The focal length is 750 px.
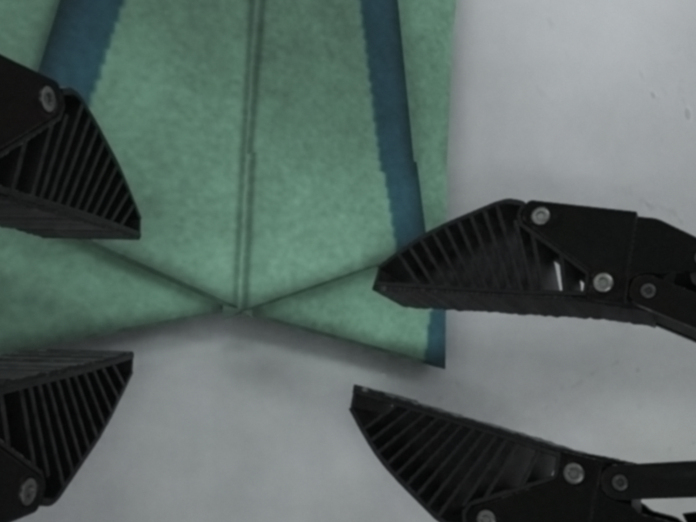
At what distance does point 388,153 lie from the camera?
0.858 feet

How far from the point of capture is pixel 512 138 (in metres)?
0.304

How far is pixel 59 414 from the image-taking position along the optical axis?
0.157 metres

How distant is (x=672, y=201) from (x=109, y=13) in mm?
256

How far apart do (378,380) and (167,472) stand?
78mm

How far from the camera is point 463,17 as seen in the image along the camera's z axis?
0.971ft

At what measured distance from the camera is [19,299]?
0.693 ft

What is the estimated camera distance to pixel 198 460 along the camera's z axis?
0.240 meters

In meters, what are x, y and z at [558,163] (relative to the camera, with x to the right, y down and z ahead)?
(0.089, -0.041, 0.314)

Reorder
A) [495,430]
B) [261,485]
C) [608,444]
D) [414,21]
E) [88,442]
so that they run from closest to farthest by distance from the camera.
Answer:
[88,442], [495,430], [261,485], [414,21], [608,444]

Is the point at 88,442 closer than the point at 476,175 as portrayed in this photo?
Yes

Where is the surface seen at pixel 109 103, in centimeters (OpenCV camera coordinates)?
(-6.9, -4.6, 22.0)

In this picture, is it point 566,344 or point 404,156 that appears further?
point 566,344

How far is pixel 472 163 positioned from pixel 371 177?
0.184 feet

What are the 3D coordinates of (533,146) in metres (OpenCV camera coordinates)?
(0.077, -0.047, 0.309)

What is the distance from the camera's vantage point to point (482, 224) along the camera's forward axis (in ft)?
0.717

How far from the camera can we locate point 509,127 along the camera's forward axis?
11.95 inches

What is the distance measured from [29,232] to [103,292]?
0.128 ft

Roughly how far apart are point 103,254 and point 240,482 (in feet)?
0.281

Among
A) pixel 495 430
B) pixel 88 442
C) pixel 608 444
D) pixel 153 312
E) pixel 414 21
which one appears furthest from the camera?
pixel 608 444

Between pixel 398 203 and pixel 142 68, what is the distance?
0.095m

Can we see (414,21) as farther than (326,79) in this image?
Yes

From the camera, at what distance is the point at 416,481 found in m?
0.203
